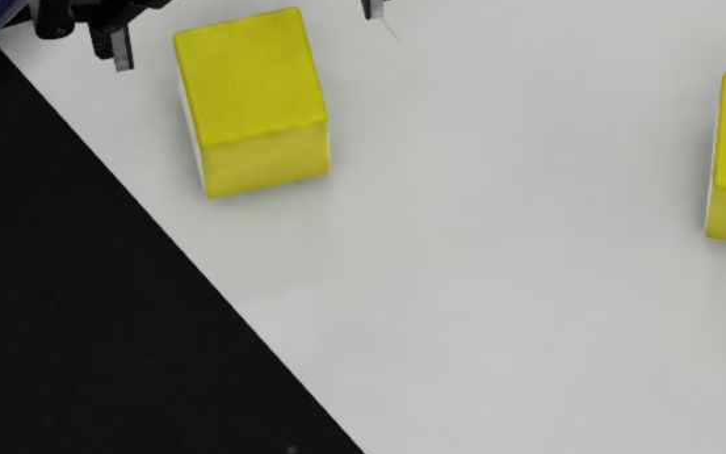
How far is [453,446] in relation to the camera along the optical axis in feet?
4.621

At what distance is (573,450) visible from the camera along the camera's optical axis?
4.616 ft

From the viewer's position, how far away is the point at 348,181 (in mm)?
1456

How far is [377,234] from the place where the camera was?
1.446m

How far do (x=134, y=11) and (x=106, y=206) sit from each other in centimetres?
12.7

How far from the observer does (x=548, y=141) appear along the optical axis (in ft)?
4.797

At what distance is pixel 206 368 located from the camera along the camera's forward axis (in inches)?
55.97

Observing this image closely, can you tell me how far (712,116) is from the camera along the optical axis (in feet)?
4.808

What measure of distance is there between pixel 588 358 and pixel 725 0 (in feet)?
0.539

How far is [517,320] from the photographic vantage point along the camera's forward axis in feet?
4.691

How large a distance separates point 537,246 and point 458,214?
0.033 metres

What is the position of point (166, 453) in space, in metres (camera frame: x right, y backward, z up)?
(-0.074, -1.407, -0.085)

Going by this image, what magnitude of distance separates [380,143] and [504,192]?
0.173 ft

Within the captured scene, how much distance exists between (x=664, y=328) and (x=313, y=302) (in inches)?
5.28

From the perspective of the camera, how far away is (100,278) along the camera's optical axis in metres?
1.438

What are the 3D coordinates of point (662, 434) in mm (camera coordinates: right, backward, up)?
(112, -1409, -78)

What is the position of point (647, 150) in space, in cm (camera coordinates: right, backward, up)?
(11.1, -146.0, 3.0)

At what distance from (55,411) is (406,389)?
0.132 meters
